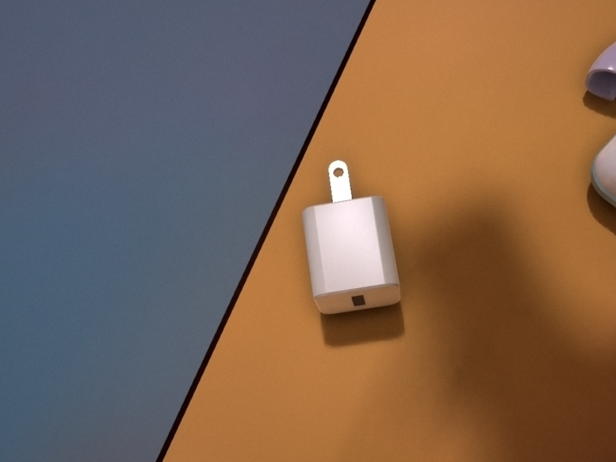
(1) what is distance of the point at (71, 381) to the camera
Use cm.
Solution: 23.8
(2) distance camera the white charger plug at pixel (344, 236)
Use cm.
Solution: 21.3
(3) Please tell me the depth of the point at (593, 358) as seen from the camera. Use cm.
Solution: 21.7
(4) Estimate the real-world distance between the point at (104, 133) and the white charger plug at pixel (344, 236). Use cm.
Solution: 10.9
(5) Could you estimate how far the point at (551, 106) is from the camera (cm)?
Solution: 24.6
(6) depth of the point at (104, 133)
Use cm.
Solution: 26.8
(7) From the camera, how far is the point at (600, 292) (cm)?
Solution: 22.3
(8) Does the gap between the lens and the point at (249, 171) exceed 11 cm?
Solution: Yes
